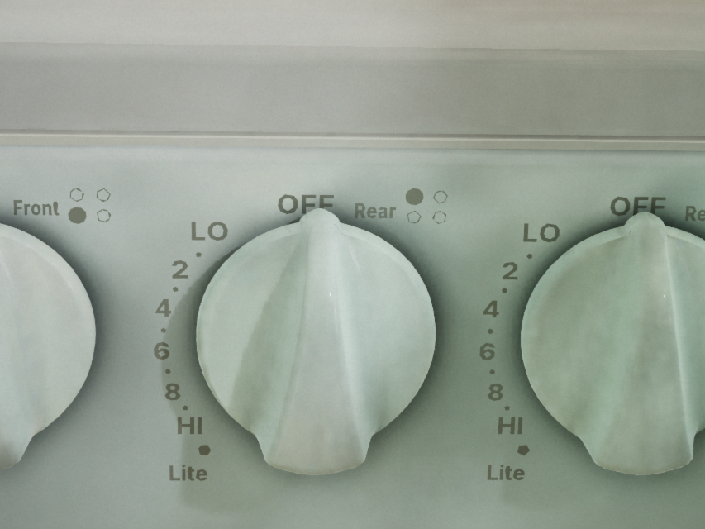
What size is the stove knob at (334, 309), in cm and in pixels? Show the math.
Physical size ≈ 5.2 cm
Edges: (243, 426), (387, 242)
Size in pixels = √((387 - 243)² + (426 - 242)²) = 234 px
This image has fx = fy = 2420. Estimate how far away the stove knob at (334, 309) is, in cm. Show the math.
Distance from the camera = focal length · physical size / size in pixels = 2420 · 5.2 / 234 = 53.8 cm
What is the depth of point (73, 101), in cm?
50.2
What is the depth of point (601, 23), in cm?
50.3
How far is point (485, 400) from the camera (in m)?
0.533
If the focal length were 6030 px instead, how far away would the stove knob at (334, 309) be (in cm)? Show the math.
Distance from the camera = focal length · physical size / size in pixels = 6030 · 5.2 / 234 = 134.0 cm
